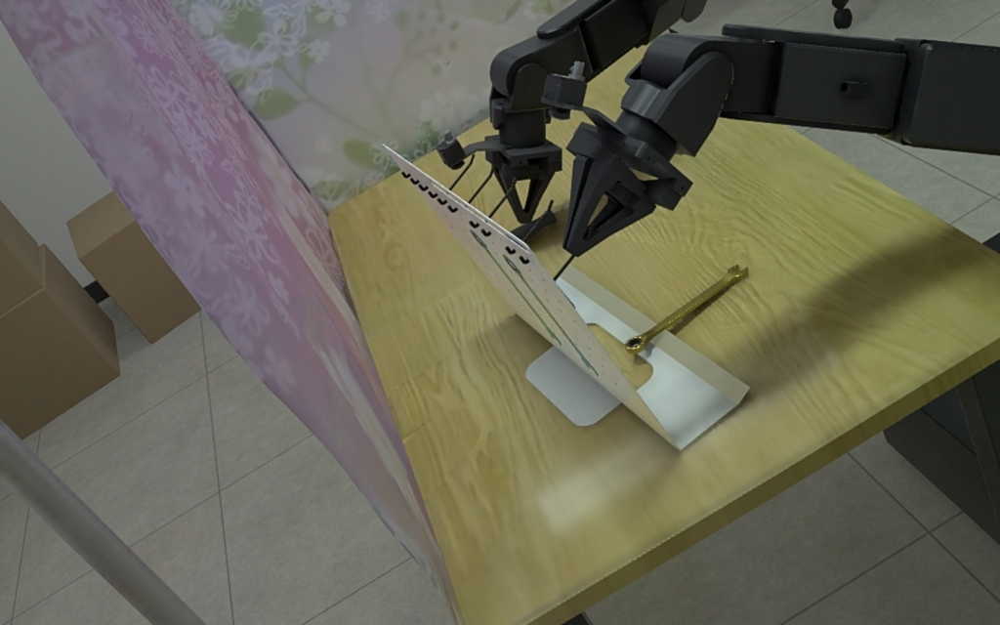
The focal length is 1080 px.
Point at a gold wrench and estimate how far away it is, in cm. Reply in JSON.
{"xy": [681, 312], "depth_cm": 111.0}
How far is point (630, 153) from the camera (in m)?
0.896
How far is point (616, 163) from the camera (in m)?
0.872
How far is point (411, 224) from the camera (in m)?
1.585
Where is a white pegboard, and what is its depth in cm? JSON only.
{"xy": [696, 395], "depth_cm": 101.8}
